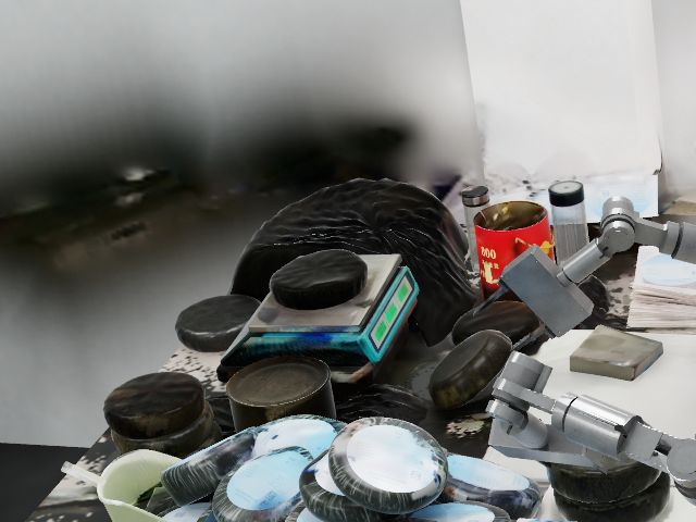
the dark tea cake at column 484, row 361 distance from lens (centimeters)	361
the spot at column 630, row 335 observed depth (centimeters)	377
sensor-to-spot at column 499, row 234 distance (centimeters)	397
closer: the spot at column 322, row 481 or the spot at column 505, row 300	spot at column 322, row 481
